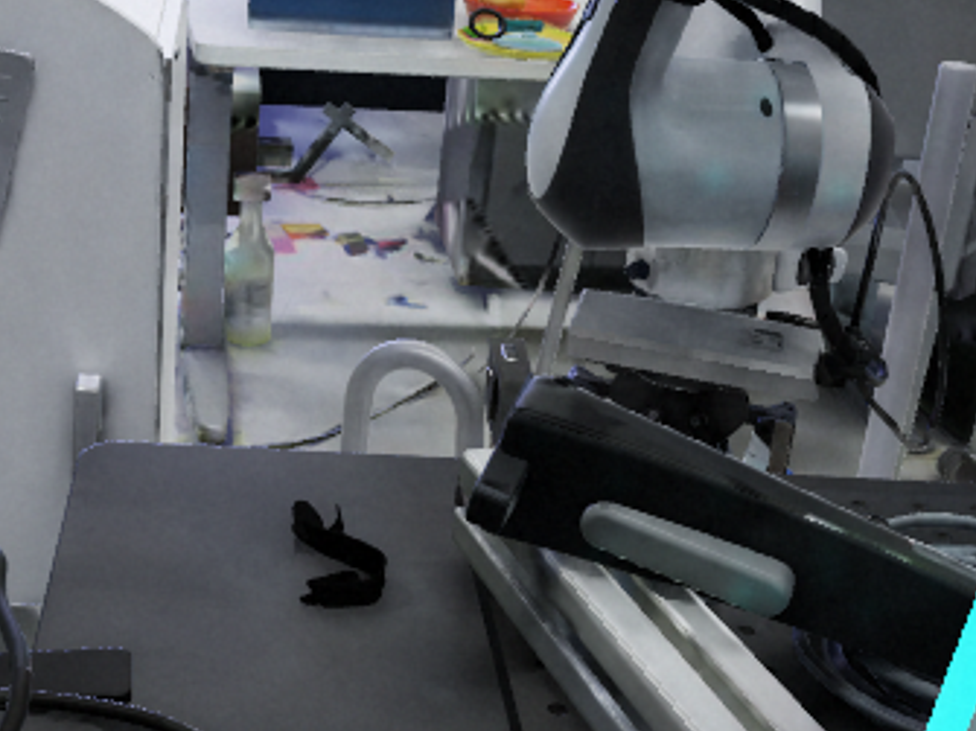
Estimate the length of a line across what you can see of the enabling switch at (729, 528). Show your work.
Actual size ≈ 4.3 cm
Opposite edges: (704, 596), (754, 466)
Apparent size = √((754 − 704)² + (596 − 466)²) = 139 px
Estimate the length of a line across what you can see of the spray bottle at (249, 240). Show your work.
Actual size ≈ 28.3 cm
Opposite edges: (249, 171), (249, 345)
Apparent size = 345 − 171 = 174 px
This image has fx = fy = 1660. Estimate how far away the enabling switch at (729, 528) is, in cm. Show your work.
Depth = focal length × actual size / apparent size = 1660 × 4.3 / 139 = 51.4 cm
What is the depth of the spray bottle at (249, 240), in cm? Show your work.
Depth = focal length × actual size / apparent size = 1660 × 28.3 / 174 = 270.0 cm
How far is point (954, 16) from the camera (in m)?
1.844
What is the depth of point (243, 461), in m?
0.692
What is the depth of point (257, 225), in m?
2.648
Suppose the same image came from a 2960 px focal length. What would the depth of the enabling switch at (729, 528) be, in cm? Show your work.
Depth = focal length × actual size / apparent size = 2960 × 4.3 / 139 = 91.6 cm
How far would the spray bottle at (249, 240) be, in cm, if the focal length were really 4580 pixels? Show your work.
Depth = focal length × actual size / apparent size = 4580 × 28.3 / 174 = 744.9 cm
